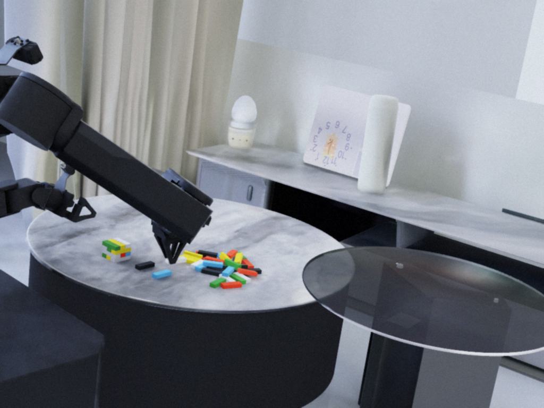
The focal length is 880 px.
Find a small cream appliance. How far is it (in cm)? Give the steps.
Pixel: (239, 120)
Edges: (240, 148), (245, 95)
Size in pixels = √((245 - 240)² + (148 - 95)²) = 53 px
Actual size ≈ 20.3 cm
Distance from the camera = focal length · actual size / size in pixels = 880 · 20.3 / 53 = 337.1 cm
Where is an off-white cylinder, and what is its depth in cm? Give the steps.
Pixel: (375, 180)
Edges: (370, 193), (385, 95)
Size in pixels = √((385 - 370)² + (193 - 95)²) = 99 px
Actual size ≈ 33.7 cm
Distance from the camera = focal length · actual size / size in pixels = 880 · 33.7 / 99 = 299.6 cm
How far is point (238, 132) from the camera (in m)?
3.351
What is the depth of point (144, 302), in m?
2.003
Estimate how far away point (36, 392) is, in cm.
175.4
